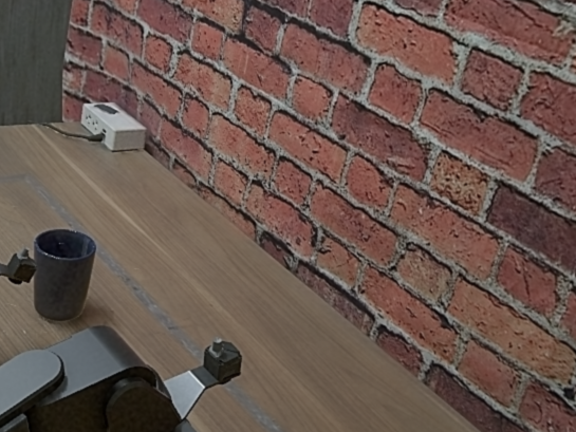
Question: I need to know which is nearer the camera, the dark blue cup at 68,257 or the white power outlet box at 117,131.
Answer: the dark blue cup

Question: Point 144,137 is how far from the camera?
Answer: approximately 171 cm

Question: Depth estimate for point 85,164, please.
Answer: approximately 161 cm

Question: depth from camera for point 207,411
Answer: approximately 106 cm

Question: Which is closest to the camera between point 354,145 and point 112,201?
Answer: point 354,145

